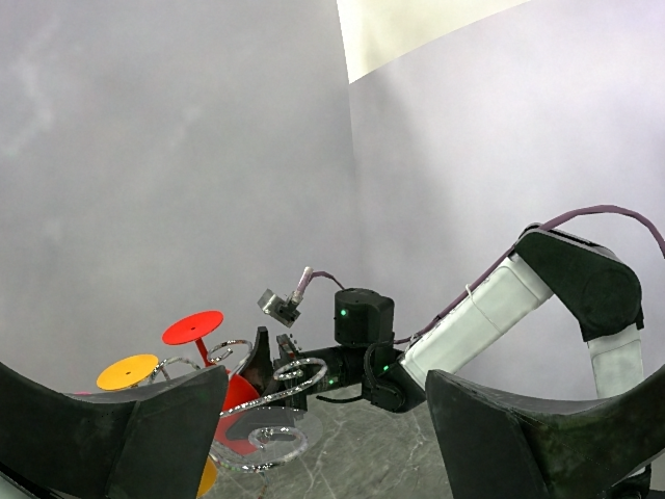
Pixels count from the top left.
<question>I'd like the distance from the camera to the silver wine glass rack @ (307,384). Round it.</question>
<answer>~23 cm</answer>
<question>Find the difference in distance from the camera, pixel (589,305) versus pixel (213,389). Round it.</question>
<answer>~8 cm</answer>
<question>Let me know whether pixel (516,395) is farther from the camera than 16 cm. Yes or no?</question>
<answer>No</answer>
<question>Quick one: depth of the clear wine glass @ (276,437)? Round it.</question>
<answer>~16 cm</answer>
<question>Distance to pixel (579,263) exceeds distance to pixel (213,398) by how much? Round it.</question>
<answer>~8 cm</answer>
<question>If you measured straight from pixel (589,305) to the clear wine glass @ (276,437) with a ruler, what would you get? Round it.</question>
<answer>~25 cm</answer>
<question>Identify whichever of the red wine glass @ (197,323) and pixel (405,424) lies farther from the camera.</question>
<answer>Pixel (405,424)</answer>
